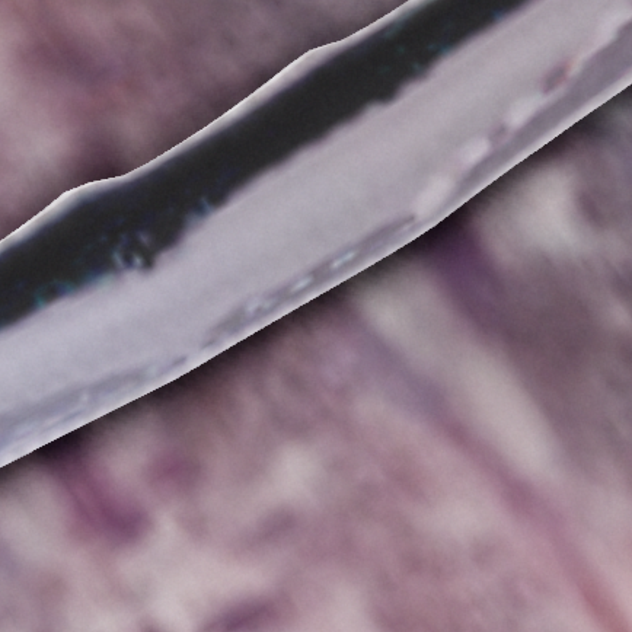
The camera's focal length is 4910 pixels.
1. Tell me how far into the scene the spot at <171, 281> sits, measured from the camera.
Close to 19.2 inches.
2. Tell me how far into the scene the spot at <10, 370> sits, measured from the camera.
Close to 19.0 inches.
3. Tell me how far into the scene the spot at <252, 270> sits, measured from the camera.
Close to 19.3 inches.
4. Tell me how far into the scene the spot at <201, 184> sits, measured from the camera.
Close to 19.3 inches.
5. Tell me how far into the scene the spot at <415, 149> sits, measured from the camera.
Close to 19.4 inches.
